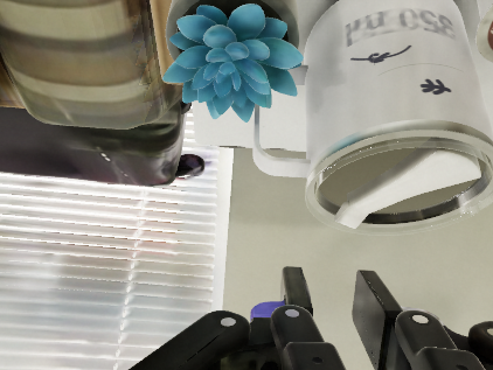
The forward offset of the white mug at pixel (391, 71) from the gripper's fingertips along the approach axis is 4.7 centimetres.
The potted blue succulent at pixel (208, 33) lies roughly 10.9 centimetres from the fingertips.
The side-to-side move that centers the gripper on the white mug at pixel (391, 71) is 3.2 centimetres right.
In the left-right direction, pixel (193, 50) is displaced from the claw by 5.4 centimetres left.
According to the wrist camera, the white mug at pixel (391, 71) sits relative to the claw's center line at 8.3 centimetres up.
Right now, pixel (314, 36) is 14.5 centimetres from the gripper tips.
